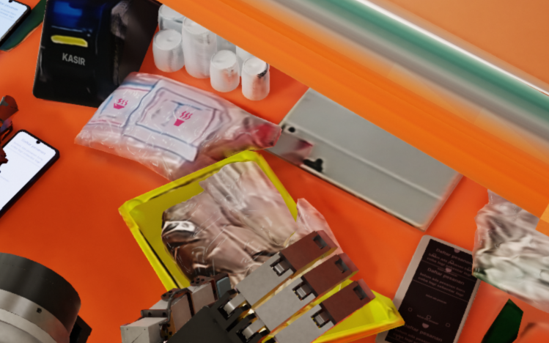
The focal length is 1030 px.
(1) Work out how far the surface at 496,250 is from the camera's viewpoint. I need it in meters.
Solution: 1.32 m
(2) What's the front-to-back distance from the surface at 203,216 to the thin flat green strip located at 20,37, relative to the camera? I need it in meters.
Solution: 0.24 m
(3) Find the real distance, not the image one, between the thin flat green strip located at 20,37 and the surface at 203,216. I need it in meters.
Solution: 0.47 m
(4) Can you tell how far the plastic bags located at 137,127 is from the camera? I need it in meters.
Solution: 1.42 m
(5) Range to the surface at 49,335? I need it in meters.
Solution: 0.74 m
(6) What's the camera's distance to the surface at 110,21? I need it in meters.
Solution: 1.47 m
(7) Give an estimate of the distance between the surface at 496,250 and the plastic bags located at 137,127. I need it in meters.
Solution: 0.51 m
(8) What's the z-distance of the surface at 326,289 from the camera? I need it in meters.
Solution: 1.05 m
